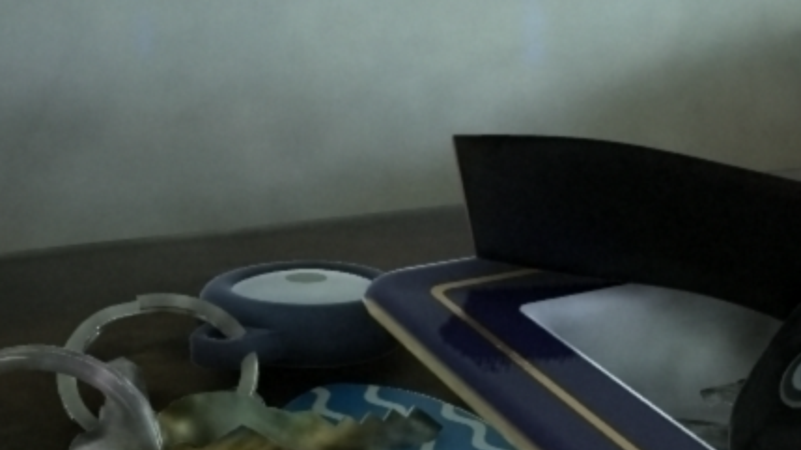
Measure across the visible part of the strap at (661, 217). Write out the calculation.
Physical size ≈ 2.1 cm
Edges: (648, 285), (675, 153)
Size in pixels = √((675 − 648)² + (285 − 153)²) = 135 px
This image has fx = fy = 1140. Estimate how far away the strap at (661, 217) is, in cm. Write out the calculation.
Distance = focal length × physical size ÷ size in pixels = 1140 × 2.1 ÷ 135 = 17.7 cm
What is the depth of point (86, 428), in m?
0.167
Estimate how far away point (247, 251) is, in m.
0.246
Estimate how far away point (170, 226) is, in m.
0.265
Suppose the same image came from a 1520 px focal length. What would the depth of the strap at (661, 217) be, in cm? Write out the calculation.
Distance = focal length × physical size ÷ size in pixels = 1520 × 2.1 ÷ 135 = 23.6 cm
